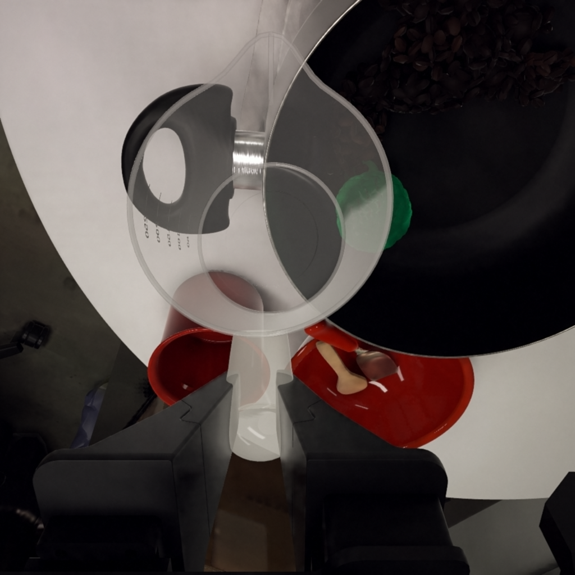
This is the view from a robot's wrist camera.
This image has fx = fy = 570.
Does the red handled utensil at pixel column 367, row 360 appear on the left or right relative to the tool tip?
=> right
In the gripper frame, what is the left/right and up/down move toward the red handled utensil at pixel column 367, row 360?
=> right by 7.9 cm, down by 16.8 cm
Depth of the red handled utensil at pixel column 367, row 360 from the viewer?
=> about 50.3 cm
